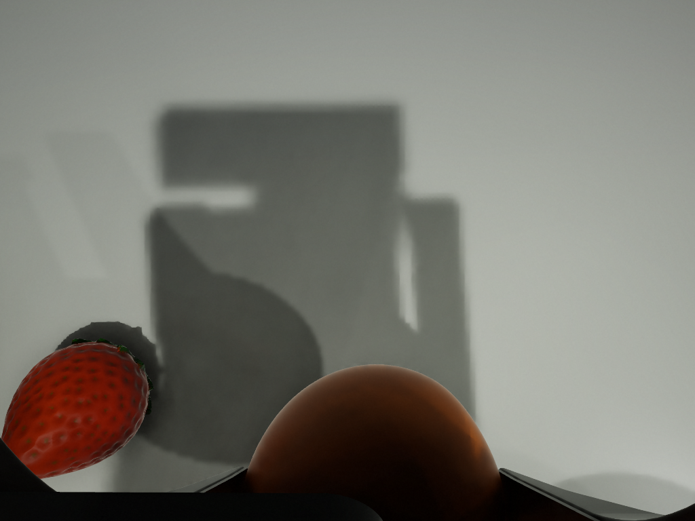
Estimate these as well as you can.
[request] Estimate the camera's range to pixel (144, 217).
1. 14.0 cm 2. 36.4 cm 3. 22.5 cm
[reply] 3
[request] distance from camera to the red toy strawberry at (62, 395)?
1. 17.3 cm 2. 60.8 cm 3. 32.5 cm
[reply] 1
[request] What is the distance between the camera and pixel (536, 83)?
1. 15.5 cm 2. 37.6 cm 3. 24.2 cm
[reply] 3
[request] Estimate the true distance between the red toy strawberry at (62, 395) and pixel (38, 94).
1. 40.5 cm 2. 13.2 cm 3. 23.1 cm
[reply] 2
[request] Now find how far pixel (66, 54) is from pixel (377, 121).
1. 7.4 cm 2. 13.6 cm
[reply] 2
